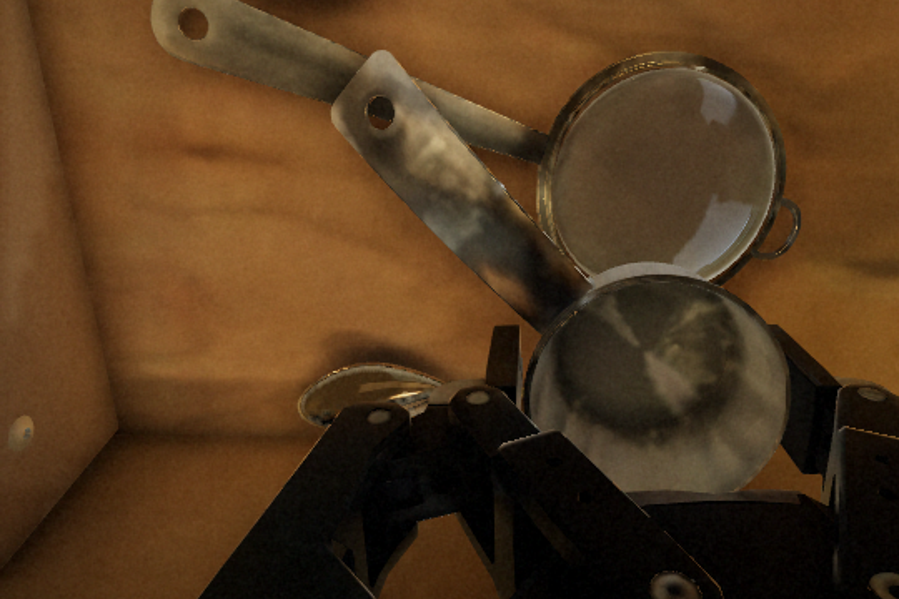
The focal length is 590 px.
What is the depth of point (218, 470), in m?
0.184
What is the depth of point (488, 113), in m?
0.160
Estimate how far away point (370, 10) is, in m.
0.153
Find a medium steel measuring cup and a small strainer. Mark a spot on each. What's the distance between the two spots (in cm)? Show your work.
Medium steel measuring cup: pixel (723, 393), depth: about 16.9 cm
Small strainer: pixel (698, 205), depth: about 15.4 cm
Difference in the image plane: about 5.3 cm
Depth difference = 16.9 - 15.4 = 1.5 cm
Total distance = sqrt(difference in the image plane^2 + depth difference^2) = sqrt(5.3^2 + 1.5^2) = 5.5 cm
